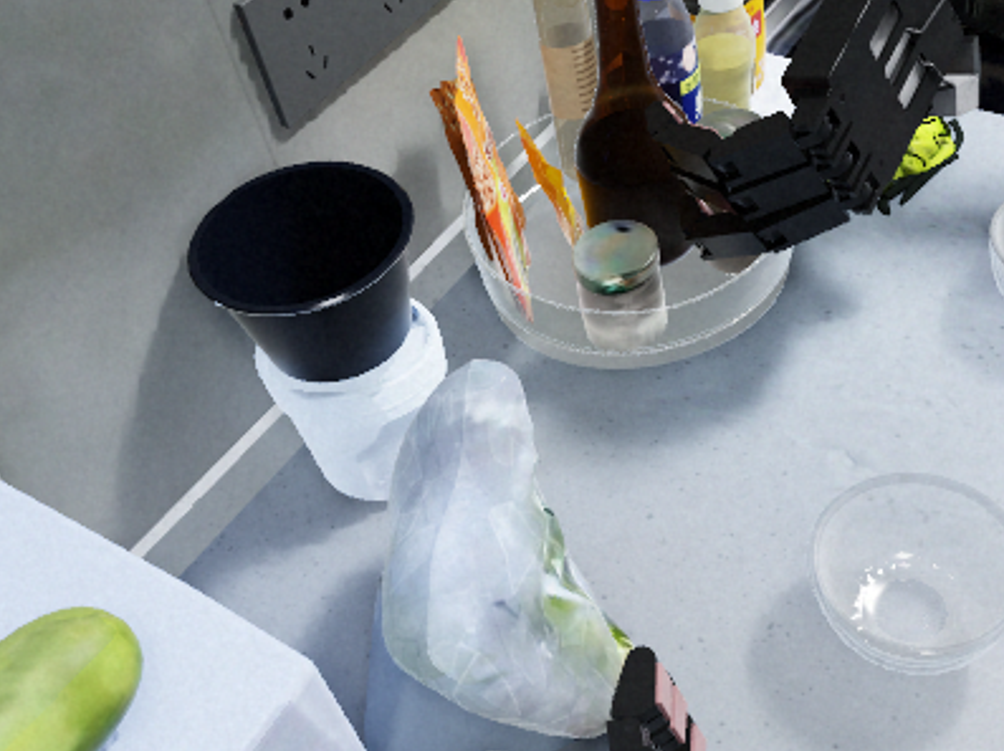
estimated width of the black tub seen at [312, 259]: 151 millimetres
distance camera to the green cucumber seen at [34, 729]: 413 millimetres
the orange seasoning packet seen at [499, 233] range from camera: 831 millimetres
distance from camera to the black tub seen at [312, 259]: 809 millimetres
